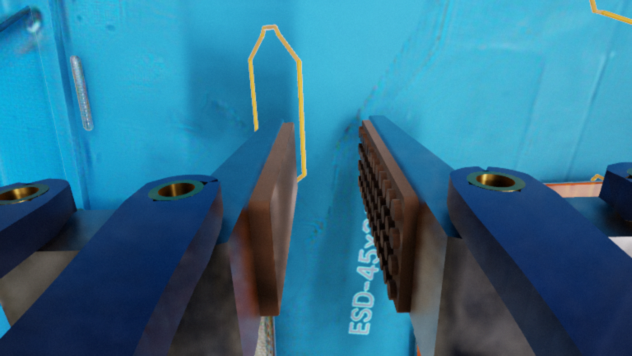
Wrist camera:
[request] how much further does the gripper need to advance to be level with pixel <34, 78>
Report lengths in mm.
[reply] Approximately 30 mm.
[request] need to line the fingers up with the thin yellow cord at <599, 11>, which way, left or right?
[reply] Right, that's it.
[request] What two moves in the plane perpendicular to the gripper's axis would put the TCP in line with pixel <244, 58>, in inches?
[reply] Move 1 in left and 1 in up.
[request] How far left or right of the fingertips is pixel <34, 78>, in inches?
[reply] Estimate: 4 in left.
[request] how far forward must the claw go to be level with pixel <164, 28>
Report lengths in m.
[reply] 0.03 m or so.
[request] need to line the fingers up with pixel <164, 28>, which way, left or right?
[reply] Pretty sure it's left.
